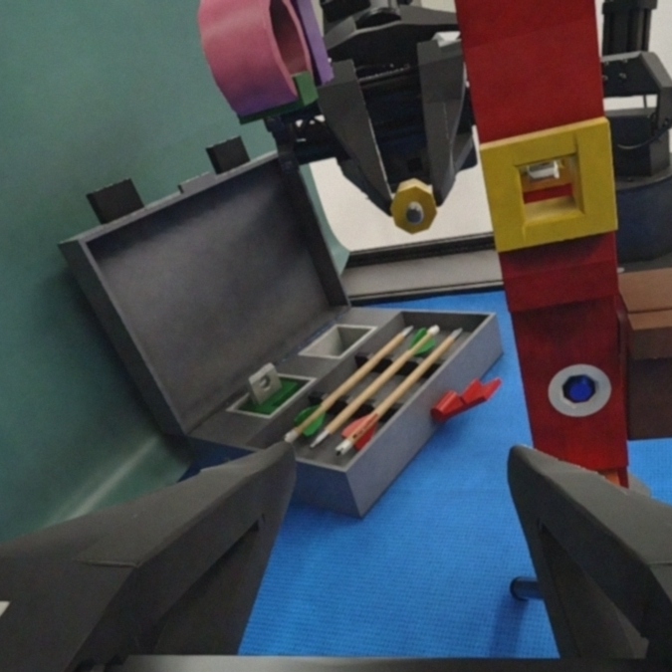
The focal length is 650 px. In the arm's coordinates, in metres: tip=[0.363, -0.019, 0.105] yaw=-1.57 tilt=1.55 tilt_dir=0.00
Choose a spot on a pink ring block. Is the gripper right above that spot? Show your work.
Pink ring block: pixel (279, 81)
Where the gripper would land: below the picture
Error right in the picture ~ -0.013 m
Error up in the picture ~ 0.056 m
Picture right, in the arm's axes = (cos(yaw), sin(yaw)) = (cos(-1.57), sin(-1.57)) = (0.001, -1.000)
Picture up, in the arm's axes = (-sin(yaw), cos(yaw)) = (1.000, 0.001)
Move = error right * picture right + error up * picture up = -0.013 * (0.001, -1.000) + 0.056 * (1.000, 0.001) = (0.056, 0.013) m
Target = tip + move = (0.363, -0.019) + (0.056, 0.013) = (0.419, -0.006) m
Distance to move = sqrt(0.056**2 + 0.013**2) = 0.057 m
Lined up (within 0.02 m)? 0.057 >= 0.02, so no
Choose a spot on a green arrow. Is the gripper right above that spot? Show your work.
Green arrow: pixel (308, 419)
Where the gripper would land: below the picture
Error right in the picture ~ -0.121 m
Error up in the picture ~ 0.302 m
Picture right, in the arm's axes = (cos(yaw), sin(yaw)) = (cos(-1.57), sin(-1.57)) = (0.001, -1.000)
Picture up, in the arm's axes = (-sin(yaw), cos(yaw)) = (1.000, 0.001)
Move = error right * picture right + error up * picture up = -0.121 * (0.001, -1.000) + 0.302 * (1.000, 0.001) = (0.302, 0.121) m
Target = tip + move = (0.363, -0.019) + (0.302, 0.121) = (0.665, 0.102) m
Distance to move = sqrt(0.302**2 + 0.121**2) = 0.325 m
Lined up (within 0.02 m)? 0.325 >= 0.02, so no
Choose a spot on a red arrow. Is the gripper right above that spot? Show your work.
Red arrow: pixel (362, 430)
Where the gripper would land: below the picture
Error right in the picture ~ -0.074 m
Error up in the picture ~ 0.273 m
Picture right, in the arm's axes = (cos(yaw), sin(yaw)) = (cos(-1.57), sin(-1.57)) = (0.001, -1.000)
Picture up, in the arm's axes = (-sin(yaw), cos(yaw)) = (1.000, 0.001)
Move = error right * picture right + error up * picture up = -0.074 * (0.001, -1.000) + 0.273 * (1.000, 0.001) = (0.273, 0.074) m
Target = tip + move = (0.363, -0.019) + (0.273, 0.074) = (0.636, 0.055) m
Distance to move = sqrt(0.273**2 + 0.074**2) = 0.283 m
Lined up (within 0.02 m)? 0.283 >= 0.02, so no
